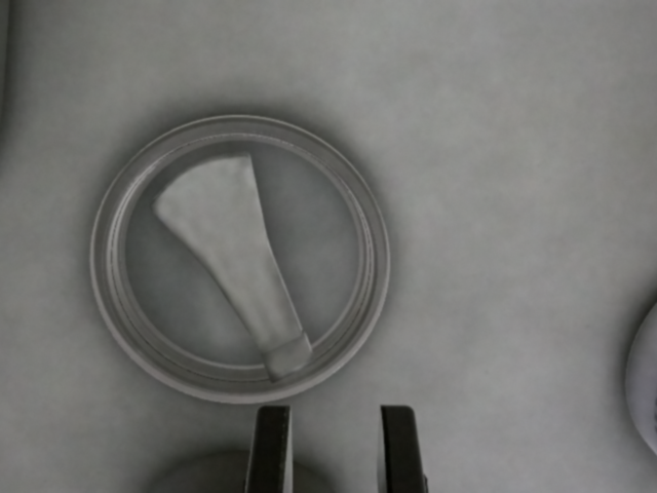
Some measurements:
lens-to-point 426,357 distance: 25.8 centimetres
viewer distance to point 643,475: 27.8 centimetres
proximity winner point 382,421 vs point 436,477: Point 382,421
